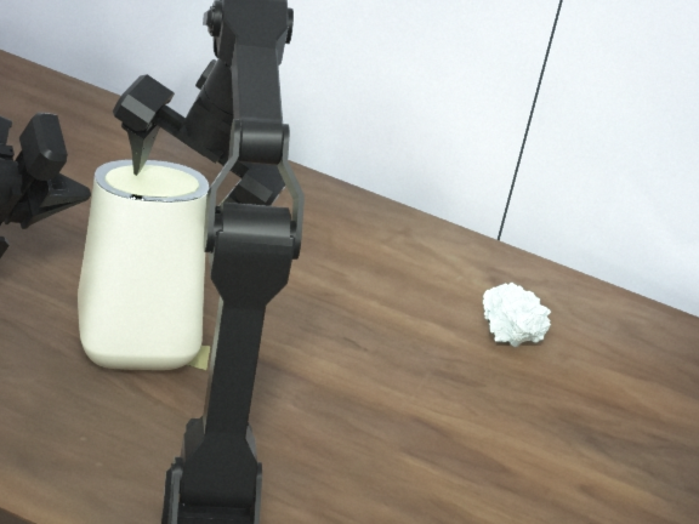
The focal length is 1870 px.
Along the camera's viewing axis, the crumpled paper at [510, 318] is 2.12 m out.
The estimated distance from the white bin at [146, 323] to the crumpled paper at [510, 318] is 0.43 m.
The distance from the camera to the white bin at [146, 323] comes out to 1.96 m.
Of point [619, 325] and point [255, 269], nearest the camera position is point [255, 269].
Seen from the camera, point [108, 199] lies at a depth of 1.92 m.
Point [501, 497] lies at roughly 1.95 m from the camera.
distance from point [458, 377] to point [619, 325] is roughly 0.24 m
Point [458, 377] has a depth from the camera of 2.10 m.
